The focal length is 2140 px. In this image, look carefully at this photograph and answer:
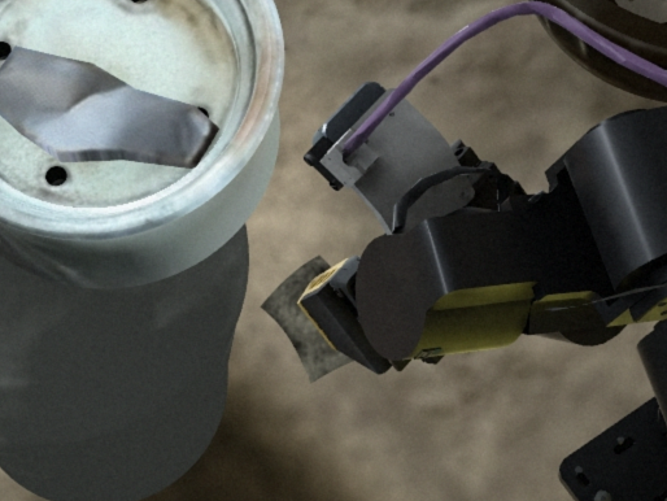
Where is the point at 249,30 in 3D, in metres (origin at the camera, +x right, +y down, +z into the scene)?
(-0.045, -0.118, 1.150)

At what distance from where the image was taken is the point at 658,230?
0.924 m

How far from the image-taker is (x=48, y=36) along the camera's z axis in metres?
1.171

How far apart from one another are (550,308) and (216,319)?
0.260 metres

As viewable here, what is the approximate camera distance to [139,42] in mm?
1169

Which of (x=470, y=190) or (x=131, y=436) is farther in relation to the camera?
(x=131, y=436)

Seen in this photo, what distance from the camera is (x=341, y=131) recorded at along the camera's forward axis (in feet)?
3.470

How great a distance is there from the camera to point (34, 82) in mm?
1159

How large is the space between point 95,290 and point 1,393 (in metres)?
0.077

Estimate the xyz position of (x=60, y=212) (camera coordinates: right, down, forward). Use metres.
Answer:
(-0.142, -0.020, 1.115)

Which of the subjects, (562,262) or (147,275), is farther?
(147,275)

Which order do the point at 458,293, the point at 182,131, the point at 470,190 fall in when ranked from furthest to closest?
the point at 182,131 → the point at 470,190 → the point at 458,293

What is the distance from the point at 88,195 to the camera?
1136 mm

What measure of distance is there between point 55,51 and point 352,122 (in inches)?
7.86

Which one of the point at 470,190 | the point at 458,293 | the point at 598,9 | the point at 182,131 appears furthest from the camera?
the point at 598,9

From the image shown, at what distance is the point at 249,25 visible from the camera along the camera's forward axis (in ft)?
3.769

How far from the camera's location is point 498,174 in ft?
3.376

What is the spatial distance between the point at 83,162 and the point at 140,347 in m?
0.108

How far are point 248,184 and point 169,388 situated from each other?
12.1 centimetres

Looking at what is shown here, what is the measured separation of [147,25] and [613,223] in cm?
34.4

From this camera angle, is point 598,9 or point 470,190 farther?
point 598,9

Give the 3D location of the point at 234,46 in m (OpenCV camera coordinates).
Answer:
(-0.054, -0.111, 1.160)

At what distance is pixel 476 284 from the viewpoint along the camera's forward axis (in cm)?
93.2
